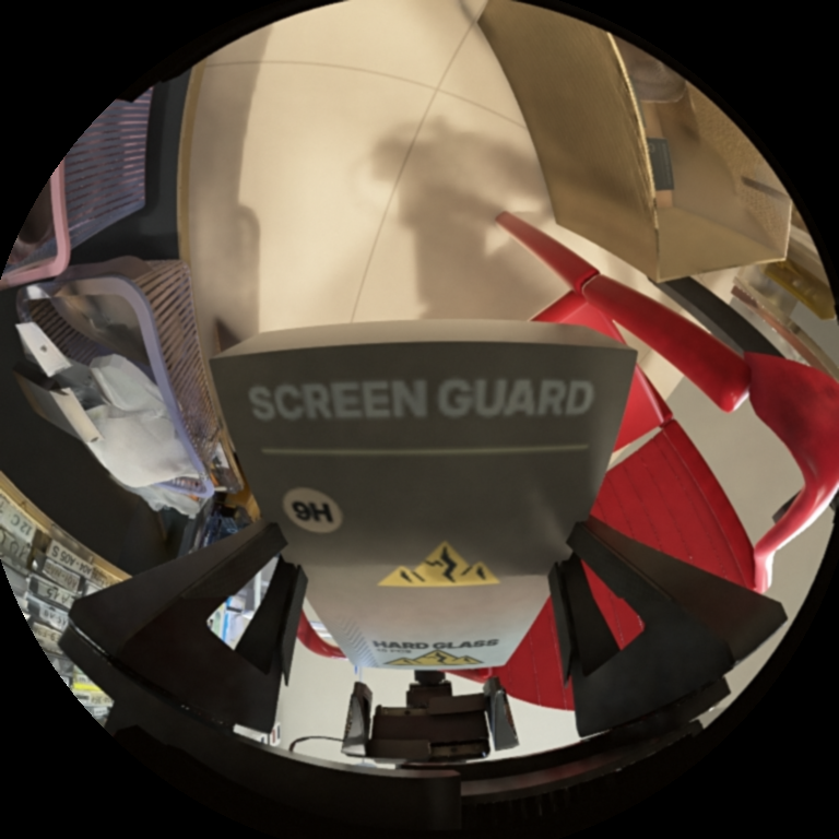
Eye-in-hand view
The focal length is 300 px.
> Do we move right or left to line up with the lilac plastic basket at pixel <184, 369>? Answer in JSON.
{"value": "left"}
> How far forward, along the gripper's axis, is the lilac plastic basket at pixel <184, 369> from the tips of the jaws, in metres? Answer in JSON.
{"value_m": 0.219}
> How far must I translate sideways so my jaws align with the white bag at pixel <138, 391>, in metres? Answer in JSON. Use signs: + is left.
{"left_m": 0.315}
> If the gripper moves 0.3 meters in the direction it points, is it still short of the white bag at pixel <138, 391>, or not? Answer in JSON.
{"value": false}
